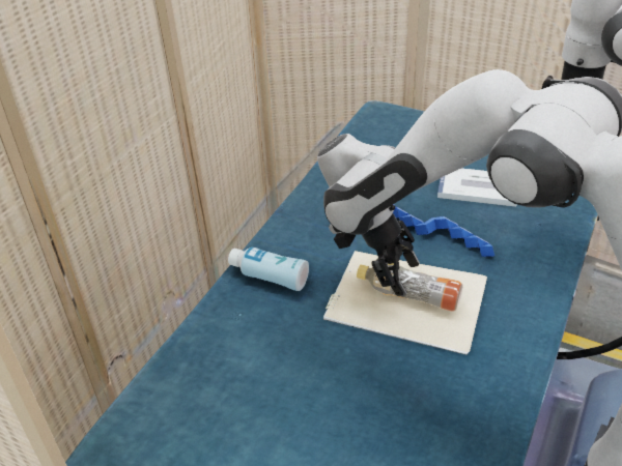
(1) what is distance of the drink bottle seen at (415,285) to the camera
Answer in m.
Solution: 1.41 m.
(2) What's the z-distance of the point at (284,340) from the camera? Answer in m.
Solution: 1.39 m.
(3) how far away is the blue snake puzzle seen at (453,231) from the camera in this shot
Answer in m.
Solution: 1.58 m.
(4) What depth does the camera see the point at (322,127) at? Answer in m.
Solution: 2.38 m.
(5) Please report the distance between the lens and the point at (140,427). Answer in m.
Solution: 1.25 m.
